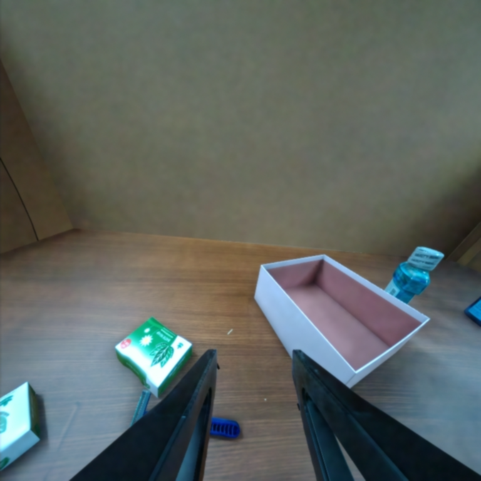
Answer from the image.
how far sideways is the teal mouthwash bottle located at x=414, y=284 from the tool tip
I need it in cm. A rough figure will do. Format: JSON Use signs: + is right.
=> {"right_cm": 29}
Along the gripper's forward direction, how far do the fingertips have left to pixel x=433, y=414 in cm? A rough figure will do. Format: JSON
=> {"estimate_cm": 11}
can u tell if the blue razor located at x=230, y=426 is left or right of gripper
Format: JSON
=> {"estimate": "left"}
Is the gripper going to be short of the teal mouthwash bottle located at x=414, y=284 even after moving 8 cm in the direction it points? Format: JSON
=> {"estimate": true}
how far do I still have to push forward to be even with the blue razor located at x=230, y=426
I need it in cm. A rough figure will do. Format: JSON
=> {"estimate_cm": 8}
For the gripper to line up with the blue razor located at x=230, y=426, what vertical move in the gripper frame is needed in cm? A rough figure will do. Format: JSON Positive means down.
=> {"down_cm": 15}
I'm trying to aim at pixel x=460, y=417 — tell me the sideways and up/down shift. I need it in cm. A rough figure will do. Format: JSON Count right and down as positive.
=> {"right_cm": 28, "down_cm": 18}
